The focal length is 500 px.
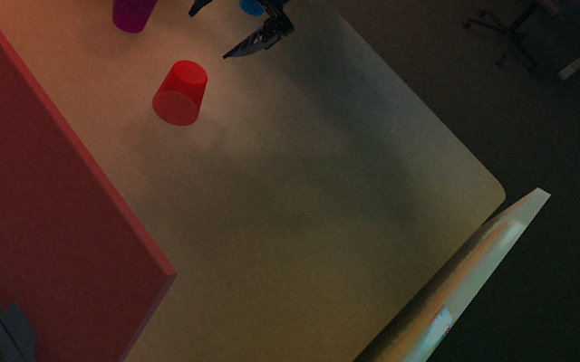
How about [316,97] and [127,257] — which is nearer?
[127,257]

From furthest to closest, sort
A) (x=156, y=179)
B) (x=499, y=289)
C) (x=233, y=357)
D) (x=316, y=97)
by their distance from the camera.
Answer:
(x=499, y=289), (x=316, y=97), (x=156, y=179), (x=233, y=357)

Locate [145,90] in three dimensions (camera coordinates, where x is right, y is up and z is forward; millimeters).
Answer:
(-236, 149, 815)

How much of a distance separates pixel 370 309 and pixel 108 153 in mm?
453

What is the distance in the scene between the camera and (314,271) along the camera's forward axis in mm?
757

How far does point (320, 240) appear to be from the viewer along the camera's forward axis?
0.799 metres

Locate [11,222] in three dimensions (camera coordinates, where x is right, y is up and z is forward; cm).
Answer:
(-20.1, -3.0, 35.9)

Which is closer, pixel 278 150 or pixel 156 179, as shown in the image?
pixel 156 179

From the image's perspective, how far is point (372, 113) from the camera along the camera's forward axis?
3.512 feet

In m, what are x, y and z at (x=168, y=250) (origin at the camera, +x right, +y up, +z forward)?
(-0.163, -0.093, 0.668)

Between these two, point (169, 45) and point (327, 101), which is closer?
point (169, 45)

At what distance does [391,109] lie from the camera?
43.88 inches

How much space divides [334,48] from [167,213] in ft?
2.093

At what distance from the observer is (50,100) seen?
262 millimetres

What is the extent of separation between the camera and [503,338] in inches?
75.94

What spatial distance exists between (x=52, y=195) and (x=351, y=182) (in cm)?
67.2

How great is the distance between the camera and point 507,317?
2.012 meters

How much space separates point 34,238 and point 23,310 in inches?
4.97

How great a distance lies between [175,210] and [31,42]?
349 millimetres

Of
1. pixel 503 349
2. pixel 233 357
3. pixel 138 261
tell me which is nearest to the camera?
pixel 138 261

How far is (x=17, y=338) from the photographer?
1.496 ft

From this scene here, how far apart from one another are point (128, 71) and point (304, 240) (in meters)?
0.401

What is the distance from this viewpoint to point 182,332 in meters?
0.613
